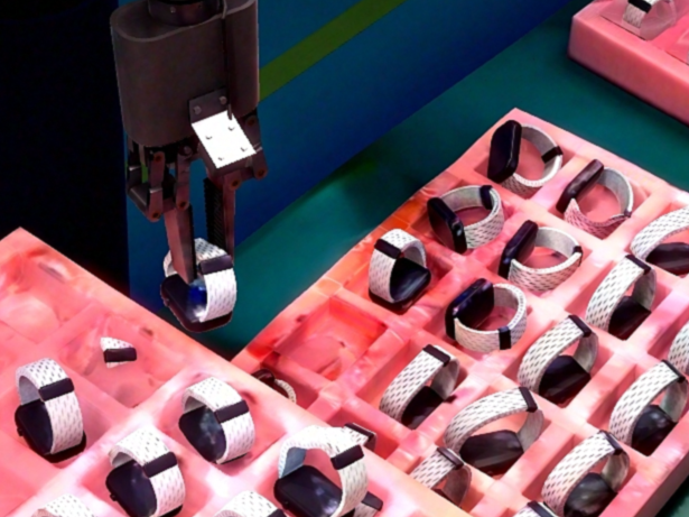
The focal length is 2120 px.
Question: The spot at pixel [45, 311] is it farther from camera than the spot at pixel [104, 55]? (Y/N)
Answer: N

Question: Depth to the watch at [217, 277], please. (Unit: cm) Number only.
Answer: 138

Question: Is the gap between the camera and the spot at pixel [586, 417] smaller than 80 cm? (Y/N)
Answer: N

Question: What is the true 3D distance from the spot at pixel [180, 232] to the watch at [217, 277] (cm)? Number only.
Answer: 4

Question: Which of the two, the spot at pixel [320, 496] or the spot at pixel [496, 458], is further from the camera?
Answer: spot at pixel [496, 458]

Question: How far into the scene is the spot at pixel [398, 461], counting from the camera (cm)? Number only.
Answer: 155

